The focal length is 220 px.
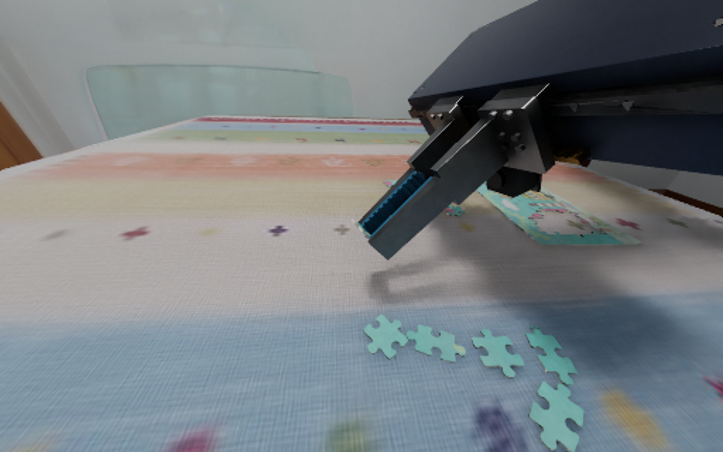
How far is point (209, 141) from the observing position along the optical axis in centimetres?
44.0

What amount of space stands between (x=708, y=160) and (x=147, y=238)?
0.309m

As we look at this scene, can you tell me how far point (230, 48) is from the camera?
1217 mm

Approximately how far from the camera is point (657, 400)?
0.102 metres

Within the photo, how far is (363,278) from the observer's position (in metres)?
0.157

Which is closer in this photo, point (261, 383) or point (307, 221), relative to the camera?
point (261, 383)

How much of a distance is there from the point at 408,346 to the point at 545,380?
0.213 ft

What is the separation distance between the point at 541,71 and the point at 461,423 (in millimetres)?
148

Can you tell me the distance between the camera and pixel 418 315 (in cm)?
13.4

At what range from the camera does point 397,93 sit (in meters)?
1.415

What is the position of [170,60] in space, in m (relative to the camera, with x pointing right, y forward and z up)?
(-1.043, 1.219, 0.904)

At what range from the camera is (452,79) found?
0.146 m

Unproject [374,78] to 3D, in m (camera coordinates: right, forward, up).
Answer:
(0.081, 1.358, 0.896)

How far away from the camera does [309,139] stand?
0.490 metres

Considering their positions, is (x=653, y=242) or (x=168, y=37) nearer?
(x=653, y=242)

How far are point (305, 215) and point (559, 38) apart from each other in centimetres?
20.3

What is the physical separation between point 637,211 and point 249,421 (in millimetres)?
415

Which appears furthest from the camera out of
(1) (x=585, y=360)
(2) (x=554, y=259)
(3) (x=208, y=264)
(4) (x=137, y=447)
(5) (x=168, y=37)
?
(5) (x=168, y=37)

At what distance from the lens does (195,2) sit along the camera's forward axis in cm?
110.7

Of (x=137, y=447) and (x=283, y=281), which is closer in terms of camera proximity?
(x=137, y=447)

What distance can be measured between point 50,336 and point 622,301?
0.336 m

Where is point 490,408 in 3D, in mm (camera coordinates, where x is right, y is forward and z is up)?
(56, 97, -79)

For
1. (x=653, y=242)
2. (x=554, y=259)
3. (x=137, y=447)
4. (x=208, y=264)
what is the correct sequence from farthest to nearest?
(x=653, y=242) > (x=554, y=259) > (x=208, y=264) > (x=137, y=447)
